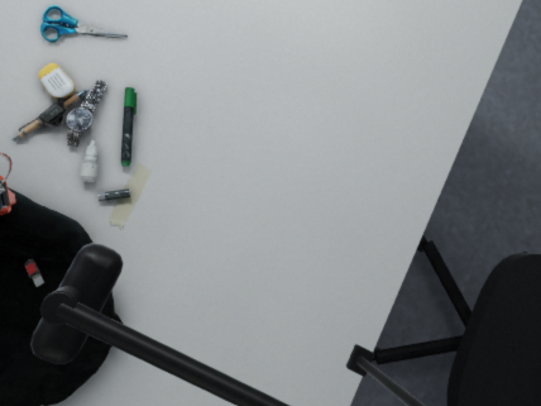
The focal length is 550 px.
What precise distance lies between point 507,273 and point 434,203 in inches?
17.18

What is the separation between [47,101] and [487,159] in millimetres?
1428

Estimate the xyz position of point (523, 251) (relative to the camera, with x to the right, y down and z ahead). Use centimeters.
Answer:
(85.2, 15.0, 180.9)

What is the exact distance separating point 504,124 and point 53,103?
1491 mm

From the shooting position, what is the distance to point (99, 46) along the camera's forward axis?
0.890m

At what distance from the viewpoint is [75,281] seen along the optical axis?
336 mm

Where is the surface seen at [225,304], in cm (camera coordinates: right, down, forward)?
(-6.6, 15.3, 91.3)

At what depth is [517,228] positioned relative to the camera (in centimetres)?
180.8

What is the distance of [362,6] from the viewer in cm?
96.0

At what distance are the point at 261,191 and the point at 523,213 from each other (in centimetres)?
124.7

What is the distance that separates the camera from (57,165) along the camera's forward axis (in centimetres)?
87.9

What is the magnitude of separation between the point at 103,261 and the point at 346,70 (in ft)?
2.337

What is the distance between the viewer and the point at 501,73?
5.956 ft

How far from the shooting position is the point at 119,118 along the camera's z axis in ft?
2.931

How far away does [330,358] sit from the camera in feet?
3.073

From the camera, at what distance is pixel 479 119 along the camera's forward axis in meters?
1.798

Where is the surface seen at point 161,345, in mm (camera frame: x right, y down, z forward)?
(-59, 76, 323)

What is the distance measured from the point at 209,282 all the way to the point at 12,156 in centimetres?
36.4
